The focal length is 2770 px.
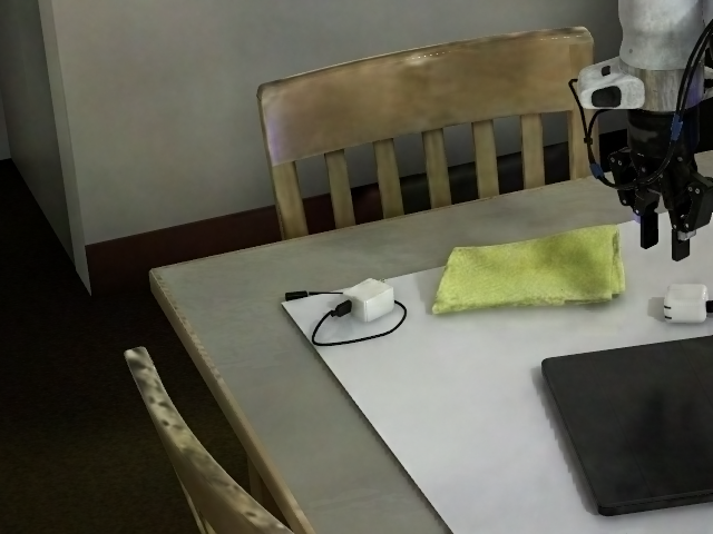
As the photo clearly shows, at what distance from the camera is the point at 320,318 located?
3.12 m

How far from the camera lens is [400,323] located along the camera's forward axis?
121.74 inches

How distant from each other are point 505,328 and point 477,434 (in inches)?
9.16

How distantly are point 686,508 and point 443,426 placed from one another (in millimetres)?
302

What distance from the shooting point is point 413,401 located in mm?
2934

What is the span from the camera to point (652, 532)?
8.744 ft

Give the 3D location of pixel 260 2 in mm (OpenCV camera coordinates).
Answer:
(-167, -458, 4801)

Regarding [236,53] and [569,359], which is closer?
[569,359]

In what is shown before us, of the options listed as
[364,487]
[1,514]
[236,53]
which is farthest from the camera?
[236,53]

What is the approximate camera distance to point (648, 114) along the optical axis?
2.86 metres

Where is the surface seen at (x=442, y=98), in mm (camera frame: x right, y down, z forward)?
(108, -211, 3470)

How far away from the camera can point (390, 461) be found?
2.84m

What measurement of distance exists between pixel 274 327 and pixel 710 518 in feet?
2.12

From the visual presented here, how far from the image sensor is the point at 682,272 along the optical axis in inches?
123.91

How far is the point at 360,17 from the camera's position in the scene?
4874 mm

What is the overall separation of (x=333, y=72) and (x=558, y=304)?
502 mm

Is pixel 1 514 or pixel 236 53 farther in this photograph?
pixel 236 53
